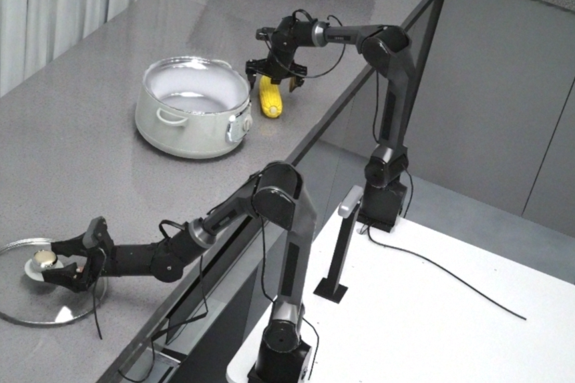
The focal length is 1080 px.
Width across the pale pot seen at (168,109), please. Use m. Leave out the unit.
0.25

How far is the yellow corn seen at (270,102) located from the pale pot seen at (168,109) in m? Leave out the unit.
0.33

